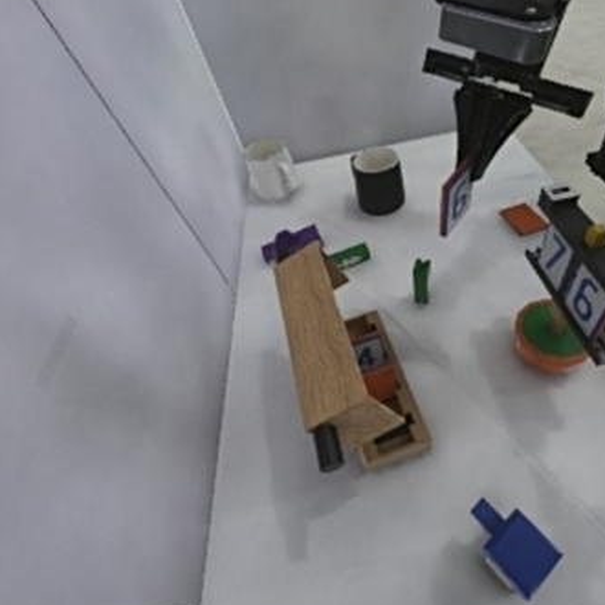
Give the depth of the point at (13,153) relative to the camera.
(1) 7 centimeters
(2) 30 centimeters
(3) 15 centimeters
(2)

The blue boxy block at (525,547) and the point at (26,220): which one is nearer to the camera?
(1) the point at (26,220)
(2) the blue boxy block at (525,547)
(2)

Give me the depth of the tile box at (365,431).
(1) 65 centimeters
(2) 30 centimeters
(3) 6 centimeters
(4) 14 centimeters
(2)

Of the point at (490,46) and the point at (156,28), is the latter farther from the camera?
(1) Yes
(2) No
(1)

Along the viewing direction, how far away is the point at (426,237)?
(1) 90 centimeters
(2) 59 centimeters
(2)

